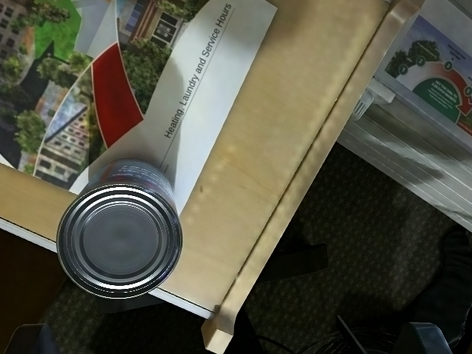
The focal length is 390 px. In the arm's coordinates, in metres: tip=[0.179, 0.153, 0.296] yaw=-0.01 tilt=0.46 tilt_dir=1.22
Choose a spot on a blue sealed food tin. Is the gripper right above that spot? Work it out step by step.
Blue sealed food tin: pixel (107, 230)
Spot straight below the gripper: (176, 171)
Offset right in the picture ≈ -0.048 m
Offset up in the picture ≈ -0.017 m
Picture right, in the arm's axes = (cos(yaw), sin(yaw)) = (cos(-0.01), sin(-0.01)) = (1.000, -0.010)
Picture up, in the arm's axes = (-sin(yaw), cos(yaw)) = (0.010, 1.000)
Move = offset right · picture right + offset up · picture up = -0.048 · (1.000, -0.010) + (-0.017) · (0.010, 1.000) = (-0.048, -0.017) m
New position = tip + move = (0.179, 0.153) + (-0.048, -0.017) = (0.131, 0.136) m
Distance to move = √((-0.048)² + (-0.017)²) = 0.051 m
Lined up (within 0.02 m)? 0.051 ≥ 0.02, so no
